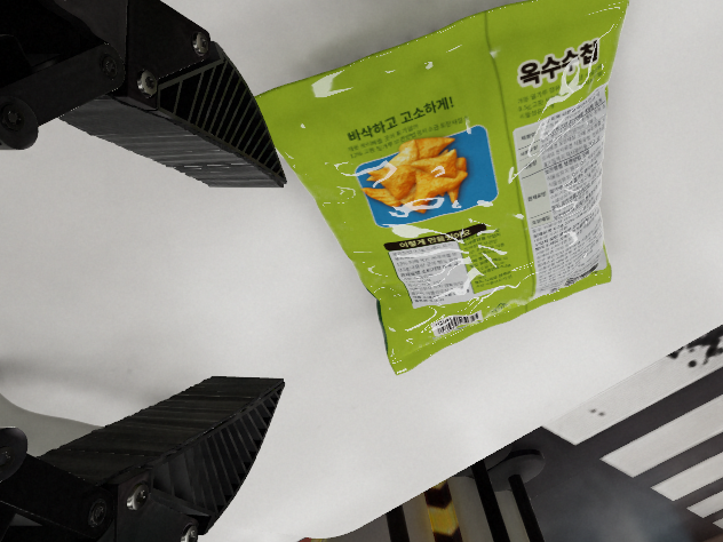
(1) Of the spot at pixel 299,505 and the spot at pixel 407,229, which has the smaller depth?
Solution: the spot at pixel 407,229
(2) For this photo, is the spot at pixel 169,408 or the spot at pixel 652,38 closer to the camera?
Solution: the spot at pixel 169,408
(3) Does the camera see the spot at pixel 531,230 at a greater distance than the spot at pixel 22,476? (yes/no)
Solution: yes
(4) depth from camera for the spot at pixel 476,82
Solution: 9.5 inches
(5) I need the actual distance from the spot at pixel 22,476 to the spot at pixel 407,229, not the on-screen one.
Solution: 8.3 inches
